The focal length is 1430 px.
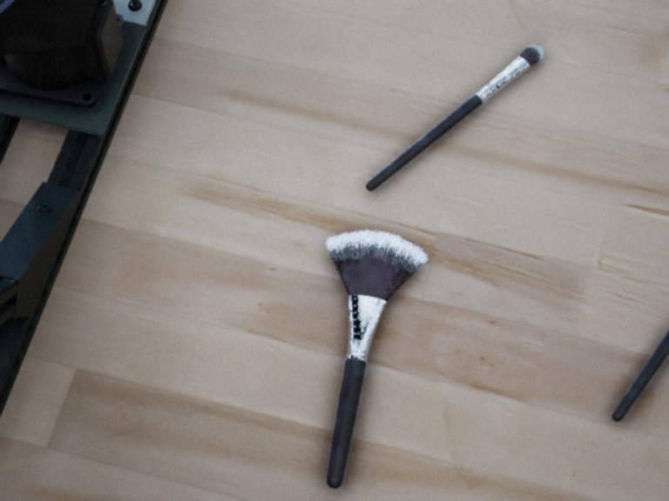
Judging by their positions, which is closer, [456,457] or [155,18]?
[456,457]

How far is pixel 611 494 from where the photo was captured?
734 mm

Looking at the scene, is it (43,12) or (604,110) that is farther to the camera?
(604,110)

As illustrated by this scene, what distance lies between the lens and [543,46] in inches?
34.03

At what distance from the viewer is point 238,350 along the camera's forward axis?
2.535ft

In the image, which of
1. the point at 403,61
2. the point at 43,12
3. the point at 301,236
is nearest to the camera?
the point at 43,12

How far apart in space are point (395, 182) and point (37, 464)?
0.253 m

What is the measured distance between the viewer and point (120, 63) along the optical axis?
0.831 meters

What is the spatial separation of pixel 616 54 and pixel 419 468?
0.948 feet

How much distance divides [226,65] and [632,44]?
245 mm

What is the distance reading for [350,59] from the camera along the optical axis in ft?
2.823

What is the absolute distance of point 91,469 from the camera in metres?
0.742

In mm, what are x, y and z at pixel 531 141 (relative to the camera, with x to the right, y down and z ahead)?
(115, -64, 833)

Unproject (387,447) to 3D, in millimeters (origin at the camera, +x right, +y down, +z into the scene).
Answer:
(27, 103, 746)

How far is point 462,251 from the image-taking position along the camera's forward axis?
80.0cm

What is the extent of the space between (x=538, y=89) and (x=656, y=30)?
85mm

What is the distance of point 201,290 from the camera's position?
0.789m
